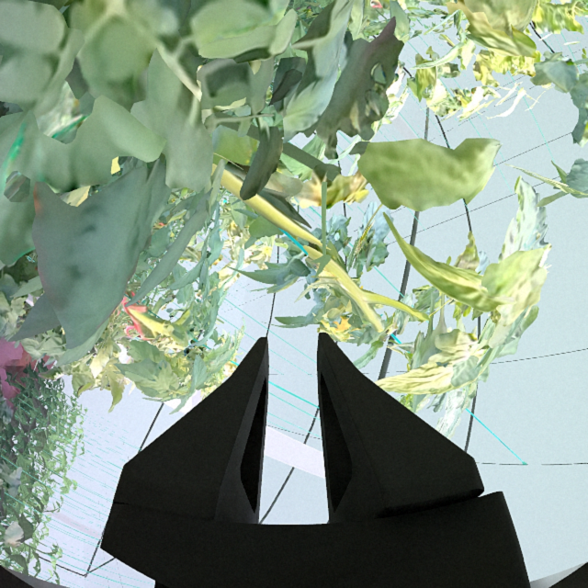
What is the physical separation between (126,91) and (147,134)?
0.037 m

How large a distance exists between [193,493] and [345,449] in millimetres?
62

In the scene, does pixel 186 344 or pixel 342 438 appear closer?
pixel 342 438

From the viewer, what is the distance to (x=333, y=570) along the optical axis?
3.1 centimetres

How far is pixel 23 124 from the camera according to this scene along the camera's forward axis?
76 millimetres

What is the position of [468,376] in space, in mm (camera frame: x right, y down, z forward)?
(109, 51, 163)

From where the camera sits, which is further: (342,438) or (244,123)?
(244,123)

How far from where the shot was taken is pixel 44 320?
126 millimetres

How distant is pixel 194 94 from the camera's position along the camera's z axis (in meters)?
0.131

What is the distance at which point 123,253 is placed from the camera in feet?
0.453

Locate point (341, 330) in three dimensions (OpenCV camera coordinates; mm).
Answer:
(55, 42, 349)

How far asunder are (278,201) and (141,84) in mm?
155

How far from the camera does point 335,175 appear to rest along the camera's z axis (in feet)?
0.739

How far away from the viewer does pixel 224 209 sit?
1.024m

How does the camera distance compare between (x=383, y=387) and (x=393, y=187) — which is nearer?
(x=393, y=187)

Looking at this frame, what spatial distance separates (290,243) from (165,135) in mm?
278

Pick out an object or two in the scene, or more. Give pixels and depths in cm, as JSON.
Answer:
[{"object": "green tomato plant", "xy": [66, 88], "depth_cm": 8.8}]

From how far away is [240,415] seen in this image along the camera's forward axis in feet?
0.204
